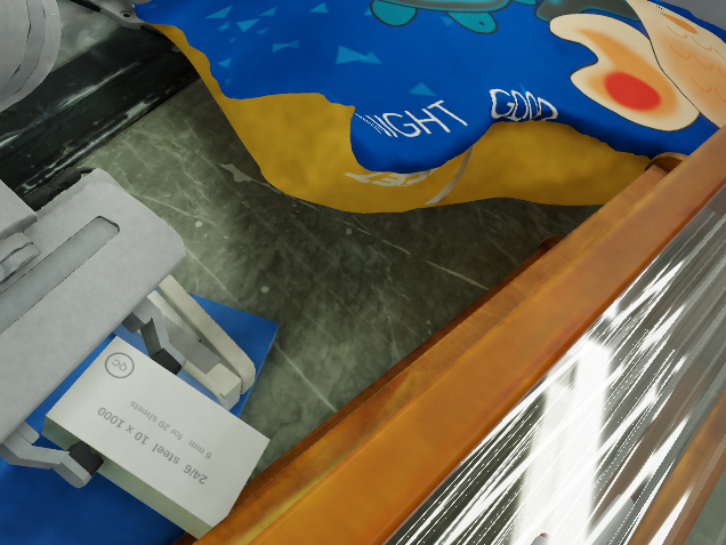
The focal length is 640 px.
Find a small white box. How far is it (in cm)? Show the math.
Pixel: (179, 449)
Opposite edges: (75, 382), (240, 493)
Apparent span = √((240 - 75)² + (493 - 382)²) = 199 px
Real span ≈ 11.0 cm
Distance from the camera = focal length × real span / apparent span = 640 × 11.0 / 199 = 35.4 cm
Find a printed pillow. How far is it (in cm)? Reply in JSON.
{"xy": [309, 70], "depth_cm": 48.0}
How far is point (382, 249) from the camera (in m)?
0.613
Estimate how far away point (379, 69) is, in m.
0.478
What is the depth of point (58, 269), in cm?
35.7
